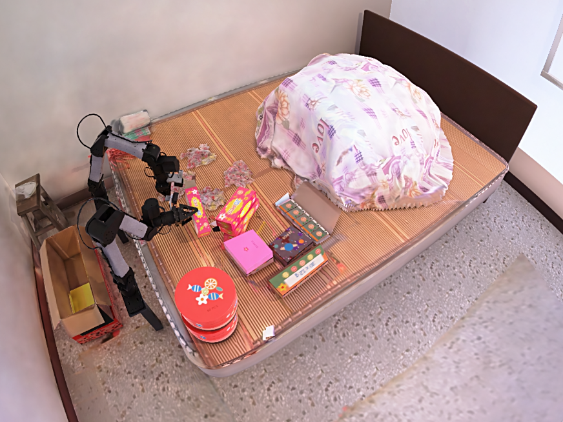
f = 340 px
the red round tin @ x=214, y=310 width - 0.2 m
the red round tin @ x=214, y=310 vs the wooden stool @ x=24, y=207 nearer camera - the red round tin
